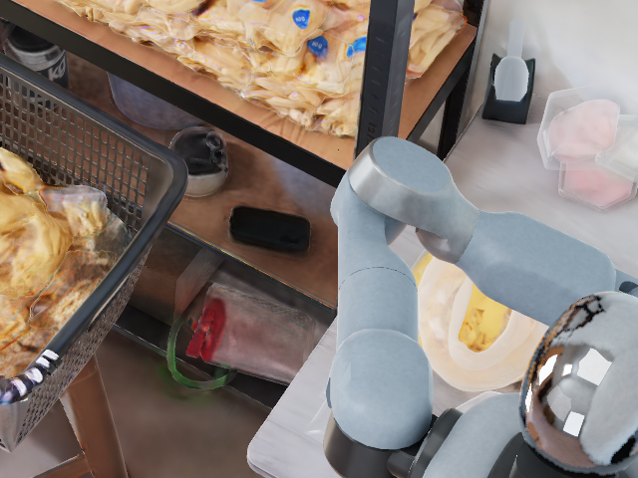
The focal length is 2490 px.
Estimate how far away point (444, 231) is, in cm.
282.7
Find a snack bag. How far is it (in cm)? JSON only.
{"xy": [233, 54], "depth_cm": 320.5}
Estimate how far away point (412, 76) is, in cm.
325.8
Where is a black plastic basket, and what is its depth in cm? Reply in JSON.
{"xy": [20, 414], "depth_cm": 323.4}
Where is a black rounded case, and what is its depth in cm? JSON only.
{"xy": [276, 223], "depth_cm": 354.7}
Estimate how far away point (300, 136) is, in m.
3.228
